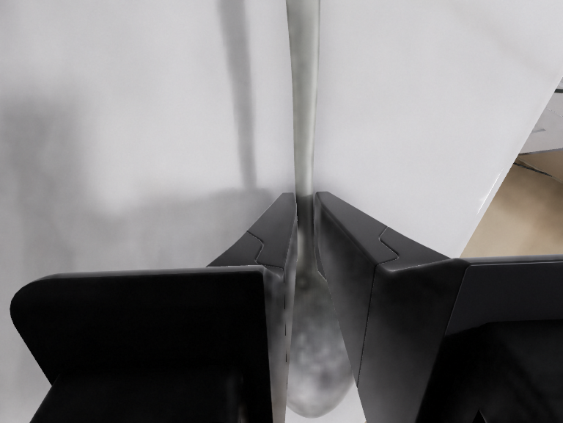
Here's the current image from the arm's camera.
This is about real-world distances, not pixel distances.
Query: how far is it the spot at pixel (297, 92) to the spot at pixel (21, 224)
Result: It's about 12.4 cm.
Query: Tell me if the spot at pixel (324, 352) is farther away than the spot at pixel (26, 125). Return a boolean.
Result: False
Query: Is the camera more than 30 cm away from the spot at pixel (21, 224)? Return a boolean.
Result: False
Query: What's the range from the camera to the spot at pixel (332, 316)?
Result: The depth is 10.8 cm.
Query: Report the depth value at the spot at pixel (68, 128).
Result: Depth: 13.0 cm.
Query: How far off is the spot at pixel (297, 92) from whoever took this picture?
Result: Looks like 10.0 cm.
